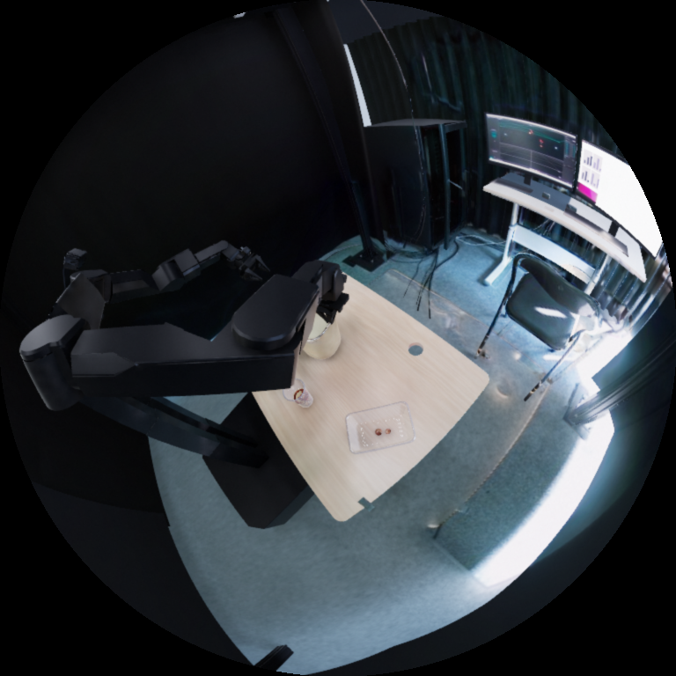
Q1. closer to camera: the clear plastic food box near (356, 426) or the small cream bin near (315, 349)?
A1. the clear plastic food box

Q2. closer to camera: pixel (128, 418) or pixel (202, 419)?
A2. pixel (128, 418)

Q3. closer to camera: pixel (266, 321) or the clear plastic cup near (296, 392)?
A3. pixel (266, 321)

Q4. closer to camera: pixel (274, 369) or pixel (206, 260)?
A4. pixel (274, 369)

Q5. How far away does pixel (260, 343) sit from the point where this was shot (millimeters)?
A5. around 250 mm

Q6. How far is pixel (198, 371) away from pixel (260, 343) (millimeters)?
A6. around 83 mm

